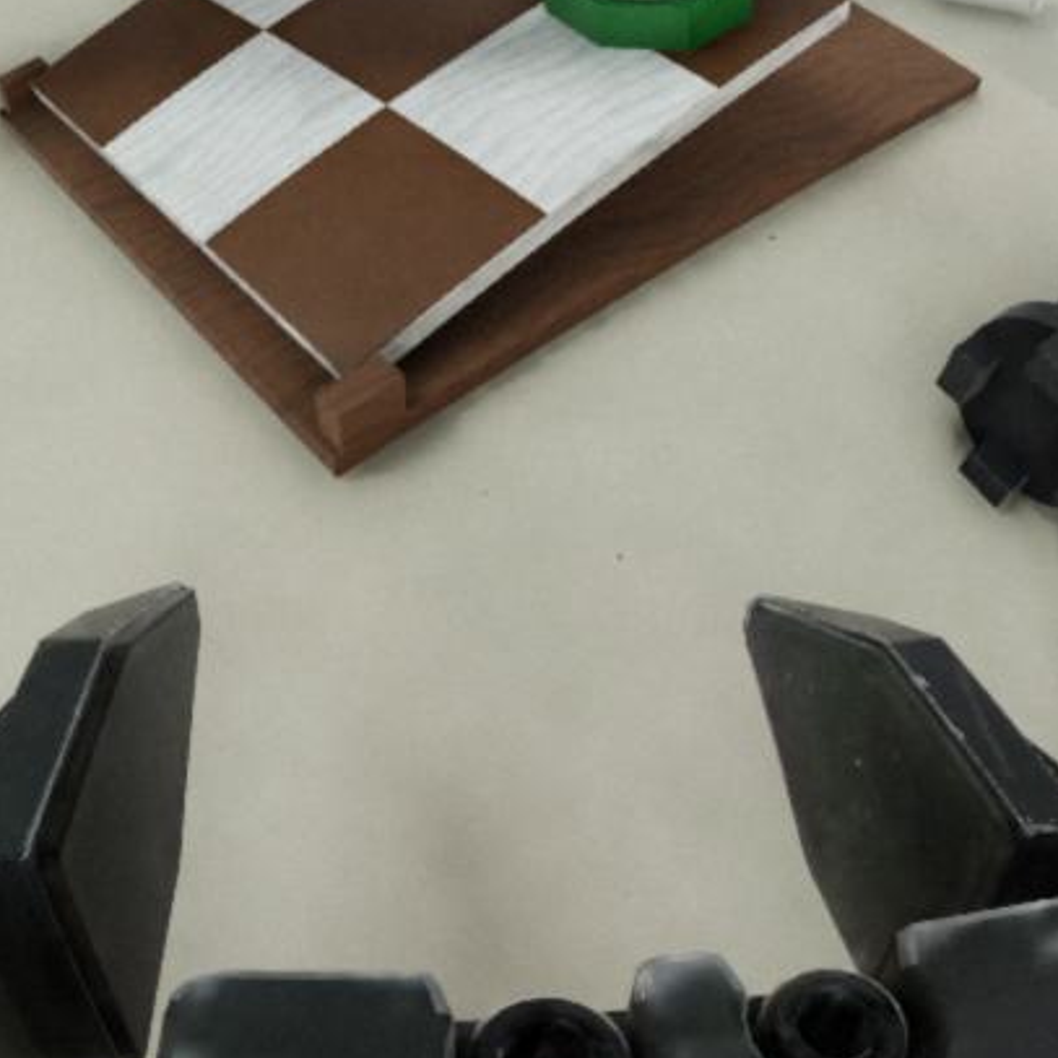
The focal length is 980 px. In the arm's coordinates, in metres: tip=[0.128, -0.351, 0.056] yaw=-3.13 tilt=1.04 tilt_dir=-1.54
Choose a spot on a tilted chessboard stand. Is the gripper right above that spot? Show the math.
Tilted chessboard stand: pixel (308, 71)
Where the gripper would land: (463, 746)
Error right in the picture ≈ -0.028 m
Error up in the picture ≈ 0.145 m
Picture right, in the arm's axes = (cos(yaw), sin(yaw)) = (cos(-3.13), sin(-3.13)) = (-1.000, -0.012)
Picture up, in the arm's axes = (-sin(yaw), cos(yaw)) = (0.012, -1.000)
Move = error right * picture right + error up * picture up = -0.028 * (-1.000, -0.012) + 0.145 * (0.012, -1.000) = (0.030, -0.145) m
Target = tip + move = (0.128, -0.351) + (0.030, -0.145) = (0.158, -0.496) m
Length of the move = sqrt(0.030^2 + (-0.145)^2) = 0.148 m
Lined up (within 0.02 m)? 0.148 >= 0.02, so no
